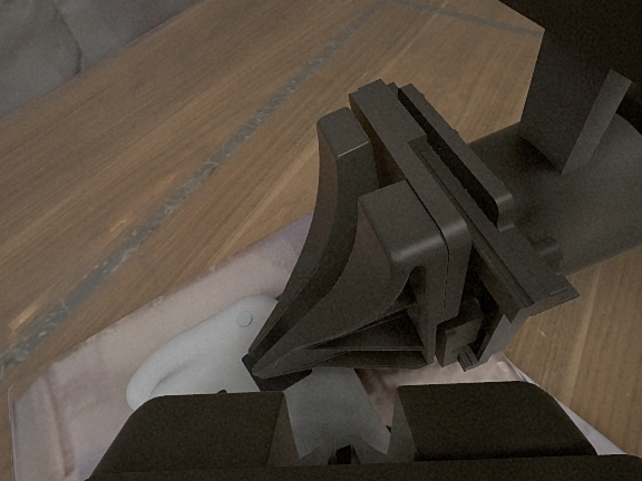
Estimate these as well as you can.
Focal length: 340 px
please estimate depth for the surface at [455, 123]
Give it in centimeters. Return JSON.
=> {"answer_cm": 38.1}
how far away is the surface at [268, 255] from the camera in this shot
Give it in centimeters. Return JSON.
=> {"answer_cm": 25.2}
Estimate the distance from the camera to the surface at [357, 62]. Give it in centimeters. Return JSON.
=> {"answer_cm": 45.1}
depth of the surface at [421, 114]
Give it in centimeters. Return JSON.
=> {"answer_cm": 8.8}
